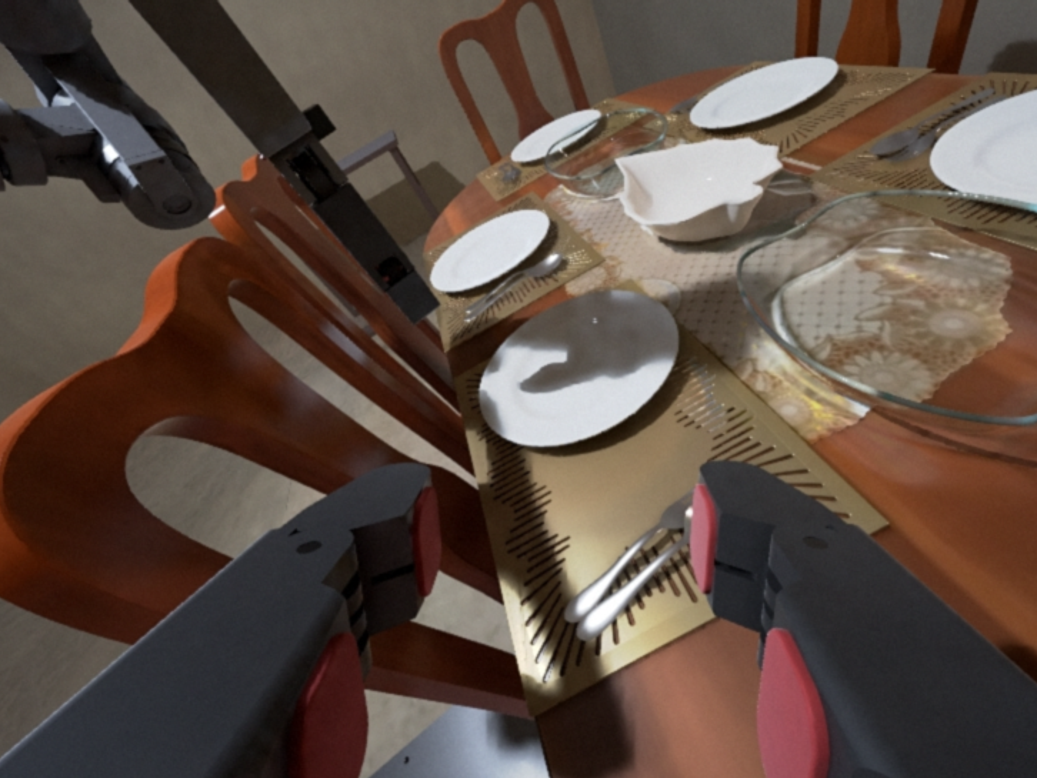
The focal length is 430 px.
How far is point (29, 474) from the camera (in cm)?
17.8
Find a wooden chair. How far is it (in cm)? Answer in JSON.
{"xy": [22, 488], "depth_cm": 17.3}
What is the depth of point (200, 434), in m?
0.285
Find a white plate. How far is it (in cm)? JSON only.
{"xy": [774, 94], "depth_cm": 84.5}
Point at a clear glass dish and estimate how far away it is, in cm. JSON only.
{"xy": [942, 291], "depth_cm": 41.8}
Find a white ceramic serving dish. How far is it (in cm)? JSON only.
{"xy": [717, 196], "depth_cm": 68.3}
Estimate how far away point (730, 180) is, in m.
0.674
